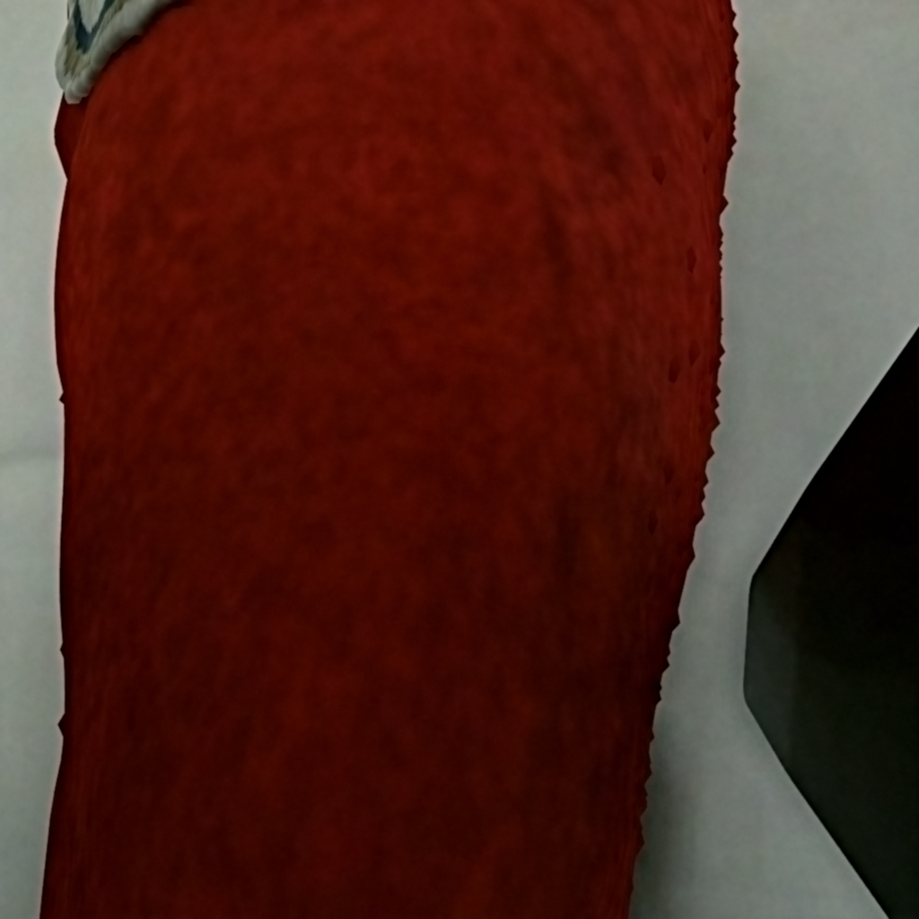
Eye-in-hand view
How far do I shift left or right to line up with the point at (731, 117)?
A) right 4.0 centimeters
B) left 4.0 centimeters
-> A)
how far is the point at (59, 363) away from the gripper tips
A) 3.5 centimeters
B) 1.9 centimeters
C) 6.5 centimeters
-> A)
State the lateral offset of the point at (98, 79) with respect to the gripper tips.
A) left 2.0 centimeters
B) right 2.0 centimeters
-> A)
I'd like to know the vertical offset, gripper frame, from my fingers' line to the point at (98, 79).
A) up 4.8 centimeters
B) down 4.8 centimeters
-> A)
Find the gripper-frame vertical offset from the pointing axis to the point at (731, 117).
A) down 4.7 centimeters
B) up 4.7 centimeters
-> B)
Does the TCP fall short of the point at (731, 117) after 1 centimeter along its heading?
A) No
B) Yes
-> B)
